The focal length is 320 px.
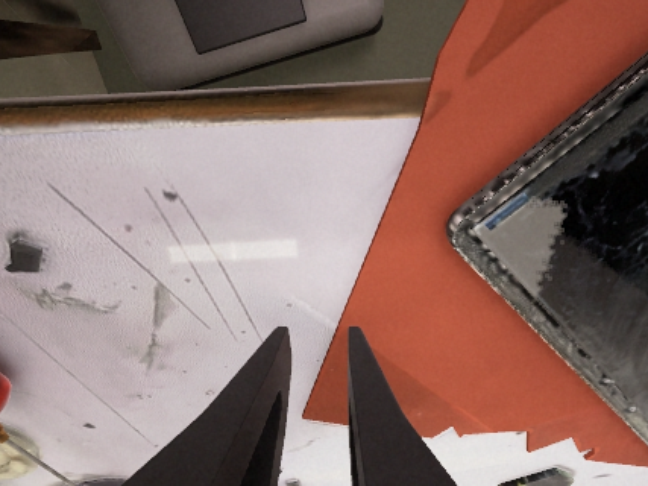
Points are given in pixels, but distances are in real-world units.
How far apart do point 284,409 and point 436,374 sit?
0.09 m

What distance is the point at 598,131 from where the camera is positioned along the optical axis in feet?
0.26

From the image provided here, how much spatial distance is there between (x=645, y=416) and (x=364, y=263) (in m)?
0.16

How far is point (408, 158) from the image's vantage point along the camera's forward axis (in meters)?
0.09

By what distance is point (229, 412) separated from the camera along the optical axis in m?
0.05

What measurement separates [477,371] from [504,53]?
0.12 meters

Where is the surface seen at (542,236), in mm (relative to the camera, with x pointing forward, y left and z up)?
(96, -69, 2)

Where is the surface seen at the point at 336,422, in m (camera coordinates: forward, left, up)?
(0.159, -0.007, -0.090)

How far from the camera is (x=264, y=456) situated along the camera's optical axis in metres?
0.07

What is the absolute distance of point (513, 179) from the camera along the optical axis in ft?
0.29

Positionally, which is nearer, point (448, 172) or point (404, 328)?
point (448, 172)

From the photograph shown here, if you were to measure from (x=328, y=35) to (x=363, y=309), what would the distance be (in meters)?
0.59

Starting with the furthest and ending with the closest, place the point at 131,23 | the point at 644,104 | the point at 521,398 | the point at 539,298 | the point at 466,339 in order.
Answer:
the point at 131,23 > the point at 521,398 > the point at 466,339 > the point at 539,298 > the point at 644,104

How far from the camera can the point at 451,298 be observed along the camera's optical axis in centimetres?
11.9

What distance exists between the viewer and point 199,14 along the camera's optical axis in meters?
0.54

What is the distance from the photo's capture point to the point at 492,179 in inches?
3.66

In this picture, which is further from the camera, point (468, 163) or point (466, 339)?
point (466, 339)

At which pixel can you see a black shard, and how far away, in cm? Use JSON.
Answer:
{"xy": [23, 249], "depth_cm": 11.0}
